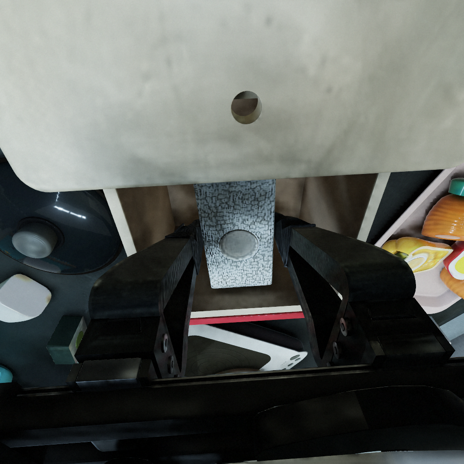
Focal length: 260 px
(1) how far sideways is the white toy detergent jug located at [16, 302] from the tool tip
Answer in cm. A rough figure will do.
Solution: left 20 centimeters
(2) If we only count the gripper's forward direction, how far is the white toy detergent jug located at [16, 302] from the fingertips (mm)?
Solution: about 40 millimeters
